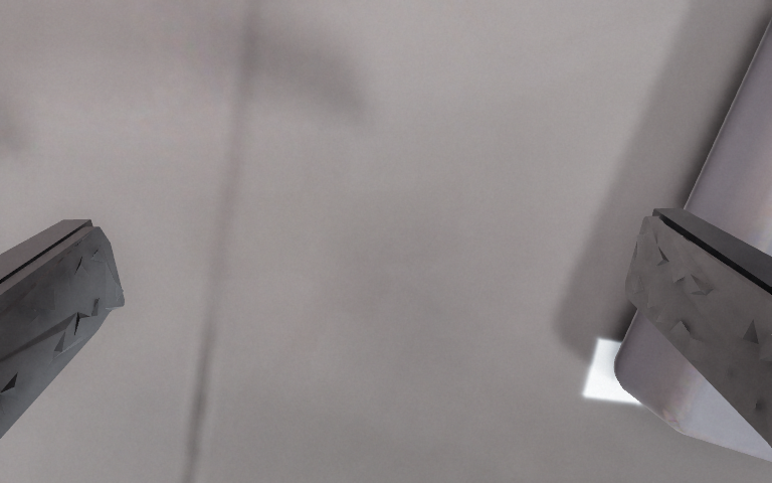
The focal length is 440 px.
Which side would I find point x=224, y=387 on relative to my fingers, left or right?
left
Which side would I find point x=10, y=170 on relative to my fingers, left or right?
left
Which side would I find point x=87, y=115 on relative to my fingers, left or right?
left
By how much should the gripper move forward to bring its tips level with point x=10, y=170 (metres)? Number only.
0.046
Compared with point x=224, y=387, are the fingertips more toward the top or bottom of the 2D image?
Top
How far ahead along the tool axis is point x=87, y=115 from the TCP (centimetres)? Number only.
5.2
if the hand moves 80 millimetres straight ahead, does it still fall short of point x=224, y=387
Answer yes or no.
No
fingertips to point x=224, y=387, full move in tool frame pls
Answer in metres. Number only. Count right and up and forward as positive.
[-0.045, -0.061, 0.034]
